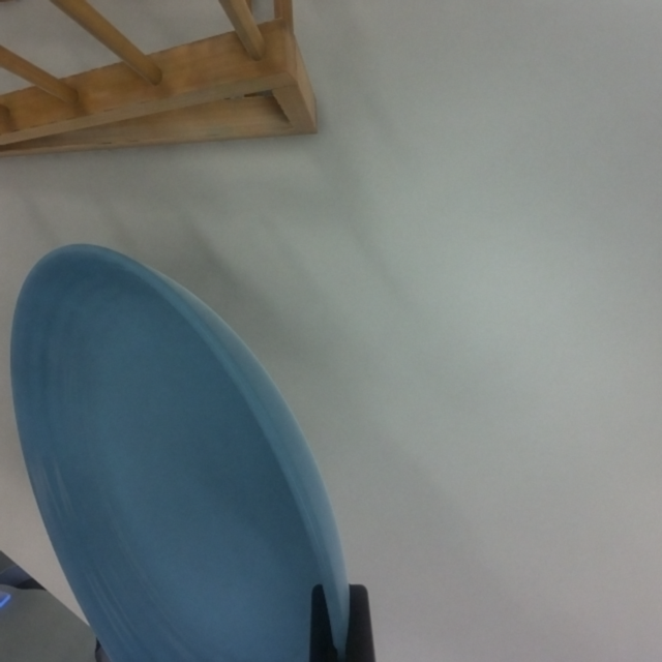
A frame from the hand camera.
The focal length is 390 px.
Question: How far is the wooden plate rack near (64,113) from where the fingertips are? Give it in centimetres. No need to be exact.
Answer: About 28 cm from the wooden plate rack near (64,113).

